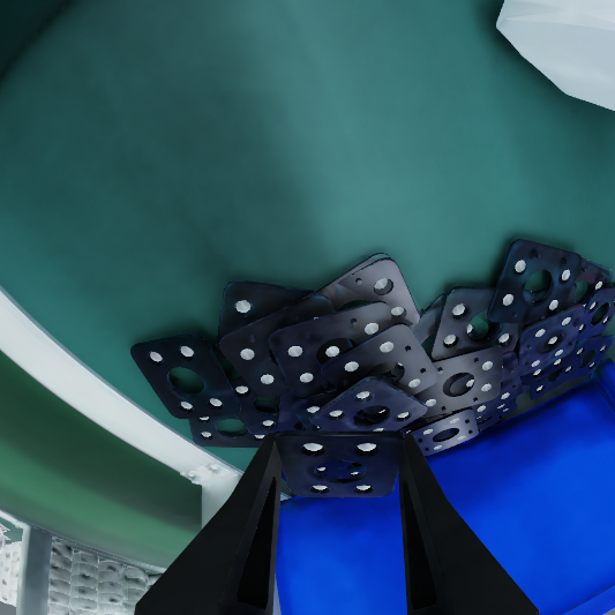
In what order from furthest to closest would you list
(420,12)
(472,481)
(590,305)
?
(472,481), (590,305), (420,12)

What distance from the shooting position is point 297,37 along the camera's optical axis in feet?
0.290

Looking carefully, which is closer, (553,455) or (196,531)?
(553,455)

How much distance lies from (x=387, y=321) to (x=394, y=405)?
0.050 m

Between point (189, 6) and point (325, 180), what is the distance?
0.081 metres

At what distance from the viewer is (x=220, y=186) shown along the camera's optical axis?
0.390 feet

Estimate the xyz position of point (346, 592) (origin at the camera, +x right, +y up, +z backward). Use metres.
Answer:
(0.024, -0.218, -0.201)

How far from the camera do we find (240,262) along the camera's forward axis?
140 mm

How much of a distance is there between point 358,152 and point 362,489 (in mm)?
137

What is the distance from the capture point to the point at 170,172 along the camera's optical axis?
0.112 metres

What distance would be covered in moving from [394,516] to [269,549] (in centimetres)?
18.6

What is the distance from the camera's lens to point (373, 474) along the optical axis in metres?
0.122

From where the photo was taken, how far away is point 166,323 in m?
0.154

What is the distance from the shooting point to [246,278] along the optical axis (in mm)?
145

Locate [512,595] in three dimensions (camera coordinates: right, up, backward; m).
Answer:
(0.042, -0.060, -0.045)

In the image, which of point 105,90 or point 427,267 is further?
point 427,267

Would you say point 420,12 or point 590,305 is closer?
point 420,12

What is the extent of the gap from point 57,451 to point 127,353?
0.515 ft

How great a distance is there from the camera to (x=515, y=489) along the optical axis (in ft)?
0.677

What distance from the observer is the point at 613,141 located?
0.354 ft

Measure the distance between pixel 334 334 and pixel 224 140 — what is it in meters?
0.091

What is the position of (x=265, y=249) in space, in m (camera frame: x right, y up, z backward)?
(-0.017, 0.023, -0.137)

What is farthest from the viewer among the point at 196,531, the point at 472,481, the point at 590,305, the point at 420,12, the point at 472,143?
the point at 196,531
